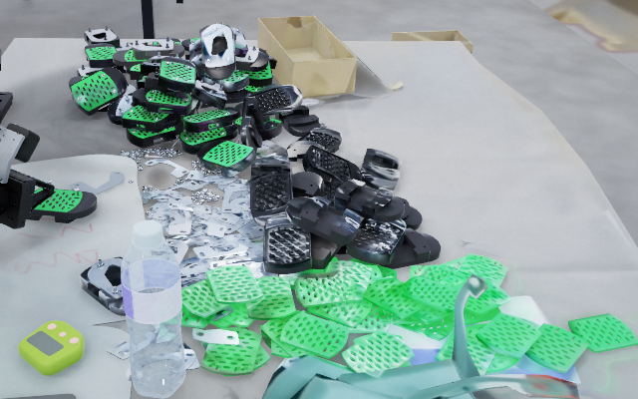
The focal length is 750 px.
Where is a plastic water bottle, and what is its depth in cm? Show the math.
Location: (144, 307)
Edge pixels: (126, 323), (181, 319)
Size in pixels = √((181 − 126)² + (323 − 319)²) = 55 px
Physical size ≈ 5.7 cm
Distance from the camera = focal length × physical size / size in pixels = 750 × 5.7 / 55 = 77.7 cm
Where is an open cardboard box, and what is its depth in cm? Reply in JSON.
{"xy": [310, 57], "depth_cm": 179.6}
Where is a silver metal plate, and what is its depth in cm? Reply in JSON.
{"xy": [199, 176], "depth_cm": 126.8}
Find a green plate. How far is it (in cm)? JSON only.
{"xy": [504, 335], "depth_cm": 94.5}
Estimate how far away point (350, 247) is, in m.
1.062
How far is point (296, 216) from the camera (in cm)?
105.7
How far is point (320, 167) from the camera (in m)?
1.250
